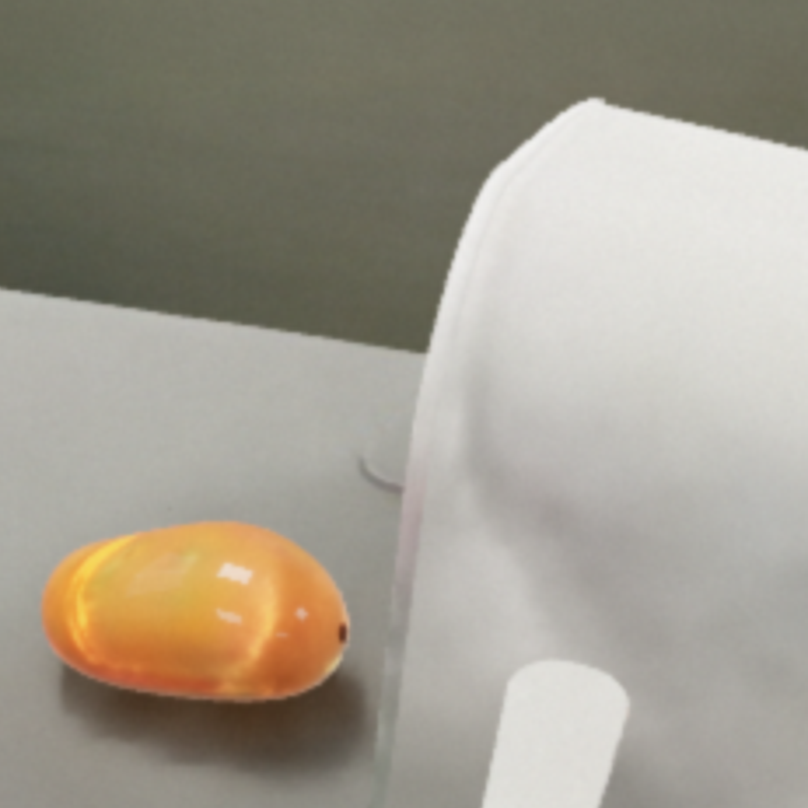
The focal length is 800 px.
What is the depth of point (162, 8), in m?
1.163
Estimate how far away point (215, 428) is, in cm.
48.0
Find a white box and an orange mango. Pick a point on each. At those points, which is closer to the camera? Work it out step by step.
White box: at (641, 655), depth ≈ 12.2 cm
Orange mango: at (187, 620), depth ≈ 25.8 cm
Compare the depths: 12.2 < 25.8
Closer to the camera: white box
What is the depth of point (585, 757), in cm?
27.3
